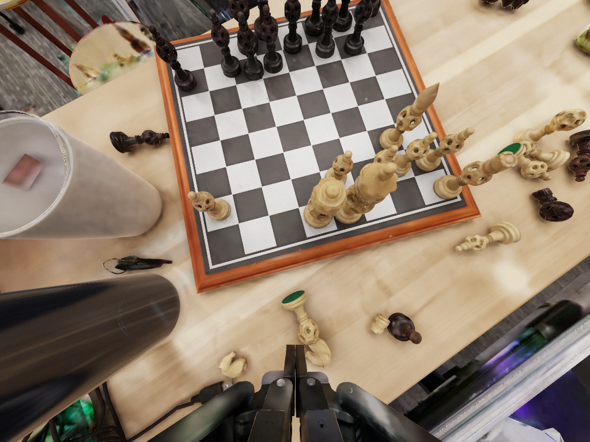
Please tell me the depth of the white cup seen at (46,205) as seen from the camera. Report lengths in m. Tell me briefly. -> 0.199 m.
From this vantage point, how far off is the point at (200,229)? Report lengths in m. Tell me briefly. -> I'd say 0.237 m.
Is the point at (465,274) less than 0.6 m away from where the picture was taken? -> yes
